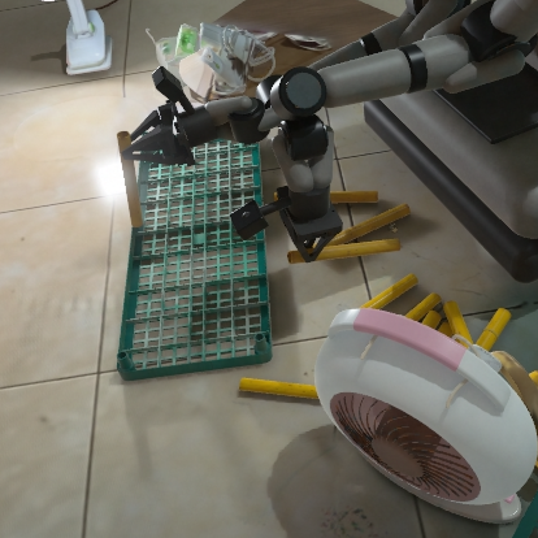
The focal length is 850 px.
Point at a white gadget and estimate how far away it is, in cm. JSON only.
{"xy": [199, 78], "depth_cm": 168.1}
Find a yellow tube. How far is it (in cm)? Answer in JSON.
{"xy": [351, 248], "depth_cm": 126.8}
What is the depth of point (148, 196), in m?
1.539
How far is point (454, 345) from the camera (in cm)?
86.2
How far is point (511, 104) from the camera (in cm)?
126.4
